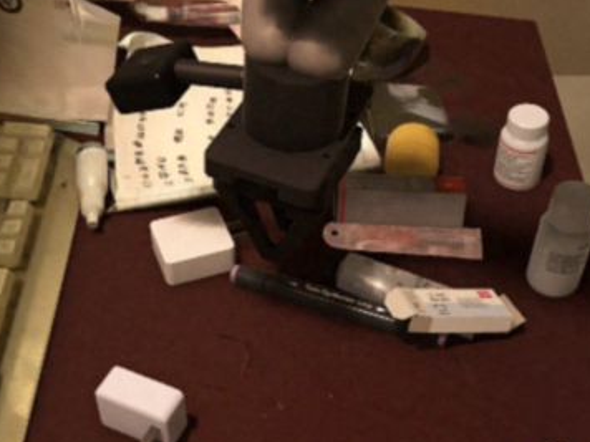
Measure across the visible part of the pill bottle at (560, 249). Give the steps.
Real size ≈ 8.2 cm
Edges: (548, 296), (580, 180)
Size in the image = √((580 - 548)² + (296 - 180)²) = 120 px
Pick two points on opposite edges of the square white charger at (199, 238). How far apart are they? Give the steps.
Real size ≈ 4.7 cm
Edges: (193, 212), (209, 276)
Size in the image = √((209 - 193)² + (276 - 212)²) = 66 px
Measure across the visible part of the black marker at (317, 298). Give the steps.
Real size ≈ 14.8 cm
Edges: (230, 273), (445, 336)
Size in the image = √((445 - 230)² + (336 - 273)²) = 224 px
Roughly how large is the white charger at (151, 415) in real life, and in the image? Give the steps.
Real size ≈ 5.4 cm
Edges: (104, 380), (178, 436)
Size in the image = √((178 - 104)² + (436 - 380)²) = 93 px
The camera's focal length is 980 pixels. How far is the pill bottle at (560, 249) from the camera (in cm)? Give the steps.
Distance = focal length · real size / size in the image = 980 · 8.2 / 120 = 67.0 cm
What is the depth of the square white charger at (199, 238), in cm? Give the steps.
Distance = focal length · real size / size in the image = 980 · 4.7 / 66 = 69.8 cm
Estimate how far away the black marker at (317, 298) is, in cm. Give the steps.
Distance = focal length · real size / size in the image = 980 · 14.8 / 224 = 64.8 cm
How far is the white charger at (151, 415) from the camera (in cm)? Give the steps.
Distance = focal length · real size / size in the image = 980 · 5.4 / 93 = 56.9 cm
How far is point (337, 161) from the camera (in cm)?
54.0
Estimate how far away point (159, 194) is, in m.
0.719
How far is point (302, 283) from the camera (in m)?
0.648
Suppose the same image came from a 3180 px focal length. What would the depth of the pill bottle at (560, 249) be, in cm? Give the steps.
Distance = focal length · real size / size in the image = 3180 · 8.2 / 120 = 217.3 cm
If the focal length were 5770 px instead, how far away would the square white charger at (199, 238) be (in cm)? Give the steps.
Distance = focal length · real size / size in the image = 5770 · 4.7 / 66 = 410.9 cm
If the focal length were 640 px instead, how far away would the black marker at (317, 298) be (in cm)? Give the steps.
Distance = focal length · real size / size in the image = 640 · 14.8 / 224 = 42.3 cm
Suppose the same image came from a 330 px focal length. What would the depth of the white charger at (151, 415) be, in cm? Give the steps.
Distance = focal length · real size / size in the image = 330 · 5.4 / 93 = 19.2 cm
